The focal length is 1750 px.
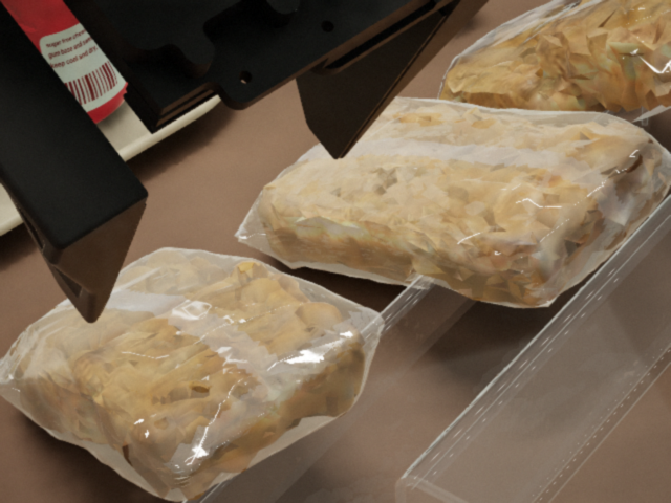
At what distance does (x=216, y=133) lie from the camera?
59.6 cm

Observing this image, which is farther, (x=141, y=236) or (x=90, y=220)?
(x=141, y=236)

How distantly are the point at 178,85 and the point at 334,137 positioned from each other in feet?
0.366

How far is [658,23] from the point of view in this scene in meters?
0.505

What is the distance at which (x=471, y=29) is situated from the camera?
629 millimetres

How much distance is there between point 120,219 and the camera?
0.322 meters

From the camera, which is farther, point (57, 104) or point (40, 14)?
point (40, 14)

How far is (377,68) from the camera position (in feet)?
1.280

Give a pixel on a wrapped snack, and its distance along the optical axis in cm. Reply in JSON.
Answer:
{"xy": [228, 372], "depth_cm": 42.3}

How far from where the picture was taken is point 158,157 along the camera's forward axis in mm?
589

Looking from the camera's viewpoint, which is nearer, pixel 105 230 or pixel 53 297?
pixel 105 230

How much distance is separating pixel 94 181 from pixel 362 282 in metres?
0.220

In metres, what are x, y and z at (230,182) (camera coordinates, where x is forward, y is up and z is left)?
(0.575, 0.023, 0.035)

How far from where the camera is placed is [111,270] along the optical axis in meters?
0.355

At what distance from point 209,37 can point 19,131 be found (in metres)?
0.039

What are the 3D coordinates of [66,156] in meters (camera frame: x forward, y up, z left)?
(0.319, 0.017, 0.049)

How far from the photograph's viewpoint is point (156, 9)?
1.010 feet

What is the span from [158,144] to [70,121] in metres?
0.274
